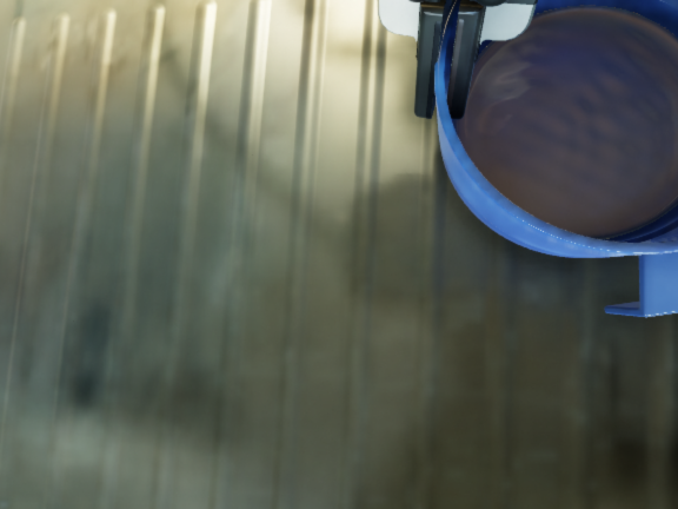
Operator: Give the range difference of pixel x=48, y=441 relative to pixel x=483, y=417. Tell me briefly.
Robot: About 0.047 m further away.
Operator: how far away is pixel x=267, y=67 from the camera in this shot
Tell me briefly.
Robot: Close to 0.182 m.
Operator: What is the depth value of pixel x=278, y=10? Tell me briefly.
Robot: It's 0.184 m away.
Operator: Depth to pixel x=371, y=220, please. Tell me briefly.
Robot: Approximately 0.162 m.
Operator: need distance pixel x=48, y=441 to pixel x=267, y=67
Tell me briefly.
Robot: Best guess: 0.208 m.
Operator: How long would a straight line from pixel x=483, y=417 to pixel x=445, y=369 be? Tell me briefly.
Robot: Estimated: 0.023 m.
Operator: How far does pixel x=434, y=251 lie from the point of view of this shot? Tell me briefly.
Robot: Depth: 0.155 m.
